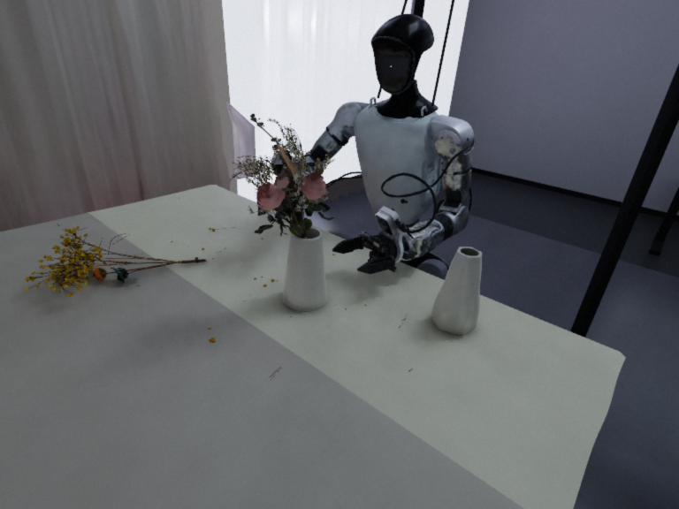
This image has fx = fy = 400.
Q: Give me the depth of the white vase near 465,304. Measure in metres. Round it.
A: ~0.68 m.
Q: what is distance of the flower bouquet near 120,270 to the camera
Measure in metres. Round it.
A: ~0.77 m.
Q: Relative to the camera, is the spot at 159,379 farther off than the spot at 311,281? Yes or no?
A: No.
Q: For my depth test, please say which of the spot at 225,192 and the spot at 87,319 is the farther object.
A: The spot at 225,192.
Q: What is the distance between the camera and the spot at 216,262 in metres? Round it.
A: ~0.87 m.
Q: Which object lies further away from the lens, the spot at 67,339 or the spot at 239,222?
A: The spot at 239,222.
